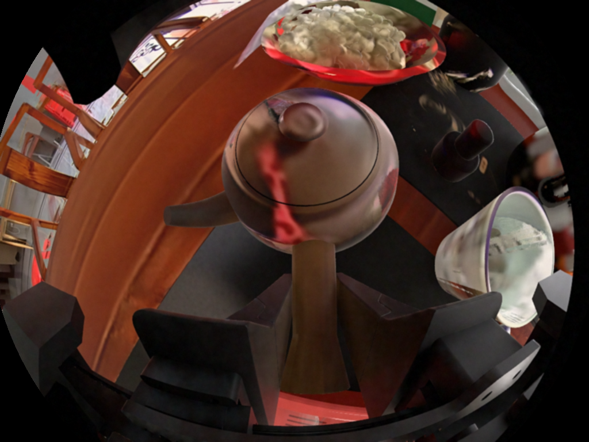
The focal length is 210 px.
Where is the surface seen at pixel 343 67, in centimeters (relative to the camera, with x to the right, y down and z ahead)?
(4.8, -15.0, 16.5)

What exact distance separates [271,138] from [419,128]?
15.3 cm

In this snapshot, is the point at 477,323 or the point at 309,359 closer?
the point at 477,323

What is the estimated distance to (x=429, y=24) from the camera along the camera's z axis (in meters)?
0.136

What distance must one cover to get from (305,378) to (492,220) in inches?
4.27

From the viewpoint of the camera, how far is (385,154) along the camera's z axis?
105 mm

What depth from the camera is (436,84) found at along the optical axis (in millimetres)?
170

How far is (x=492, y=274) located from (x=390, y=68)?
0.687 feet

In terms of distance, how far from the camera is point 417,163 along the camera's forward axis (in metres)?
0.160

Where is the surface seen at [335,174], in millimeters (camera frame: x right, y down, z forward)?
(19, -22, 96)

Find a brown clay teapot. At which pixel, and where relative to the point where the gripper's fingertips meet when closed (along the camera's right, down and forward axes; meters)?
[312, 354], offset (-0.003, 0.017, -0.041)

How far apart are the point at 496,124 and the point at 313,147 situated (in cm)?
25.6

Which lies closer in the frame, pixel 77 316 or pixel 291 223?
pixel 77 316

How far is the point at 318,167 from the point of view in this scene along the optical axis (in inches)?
3.77

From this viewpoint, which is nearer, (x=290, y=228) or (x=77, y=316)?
(x=77, y=316)

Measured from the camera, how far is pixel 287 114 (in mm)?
90

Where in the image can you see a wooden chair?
(65, 184)

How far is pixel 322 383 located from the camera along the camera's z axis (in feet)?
0.192

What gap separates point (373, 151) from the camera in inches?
3.92
